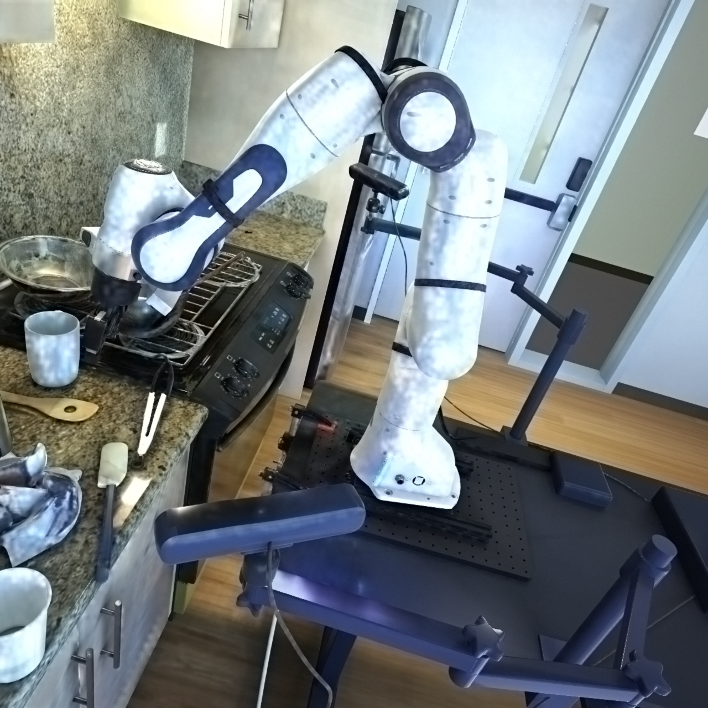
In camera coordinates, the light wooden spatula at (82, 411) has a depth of 1004 mm.
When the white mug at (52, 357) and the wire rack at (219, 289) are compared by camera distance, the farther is the wire rack.
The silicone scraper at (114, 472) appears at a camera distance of 899 mm.
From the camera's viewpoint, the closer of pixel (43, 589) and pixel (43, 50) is pixel (43, 589).
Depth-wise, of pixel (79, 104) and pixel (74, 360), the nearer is pixel (74, 360).
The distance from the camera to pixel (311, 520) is 444 mm.
